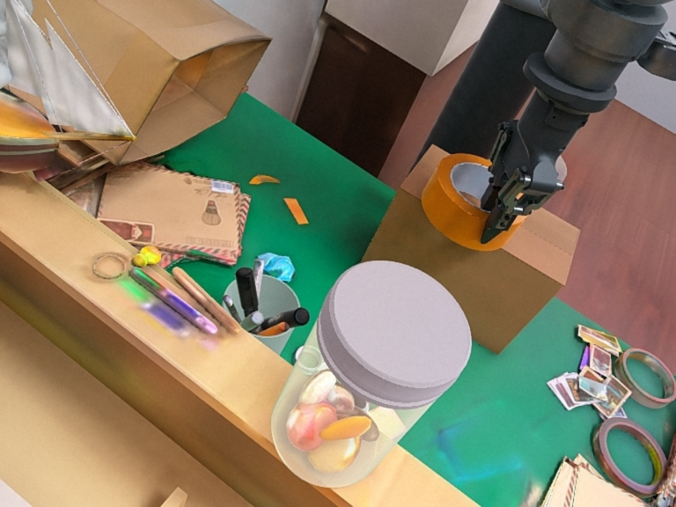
Q: I need to know which is nearer the camera, the spot at pixel [363, 113] or the thin tape ring located at [665, 371].
A: the thin tape ring located at [665, 371]
Q: Distance, the thin tape ring located at [665, 371] to the model sailing ship located at [93, 113]?
A: approx. 822 mm
Q: So how far away from us is the clear jar located at [313, 442] in this picture?
A: approx. 360 mm
Q: Determine whether the model sailing ship located at [93, 113] or the spot at pixel [588, 448] is closer to the camera.
A: the model sailing ship located at [93, 113]
Q: Next, the distance between the clear jar located at [313, 442] and the spot at pixel [301, 107].
A: approx. 1651 mm
Q: Distance from camera to the spot at pixel [311, 63] minus distance to the spot at pixel [86, 491]: what is it?
A: approx. 1224 mm
Q: I need to know which of the spot at pixel [573, 128] and the spot at pixel [301, 107] is farther from the camera.
A: the spot at pixel [301, 107]
